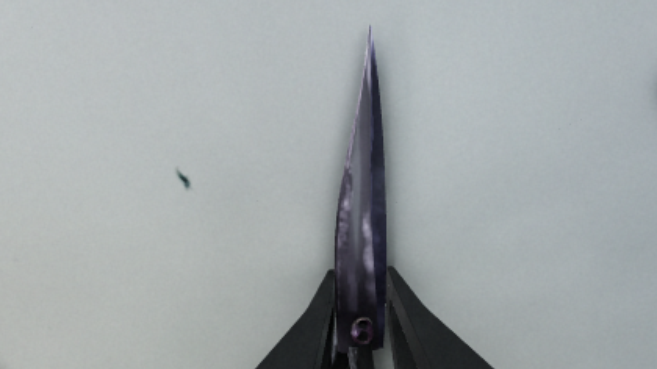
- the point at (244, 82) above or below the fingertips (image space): Above
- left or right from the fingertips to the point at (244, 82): Left
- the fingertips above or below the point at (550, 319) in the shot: Above
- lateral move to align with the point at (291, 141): 3.2 centimeters to the left
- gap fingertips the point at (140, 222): 11.2 centimeters
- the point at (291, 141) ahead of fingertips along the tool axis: 3.0 centimeters
